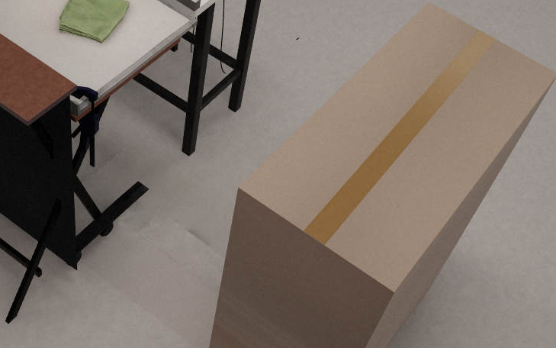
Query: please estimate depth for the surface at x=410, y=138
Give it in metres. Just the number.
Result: 1.8
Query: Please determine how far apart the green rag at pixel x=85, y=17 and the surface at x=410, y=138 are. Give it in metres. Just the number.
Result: 0.9
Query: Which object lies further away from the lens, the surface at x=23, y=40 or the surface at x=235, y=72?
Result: surface at x=235, y=72
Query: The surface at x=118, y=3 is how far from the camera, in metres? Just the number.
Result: 2.2
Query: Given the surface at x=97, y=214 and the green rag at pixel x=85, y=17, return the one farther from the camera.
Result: surface at x=97, y=214
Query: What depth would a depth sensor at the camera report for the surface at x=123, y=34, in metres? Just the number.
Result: 2.2
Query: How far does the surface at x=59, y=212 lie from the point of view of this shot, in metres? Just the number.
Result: 2.3
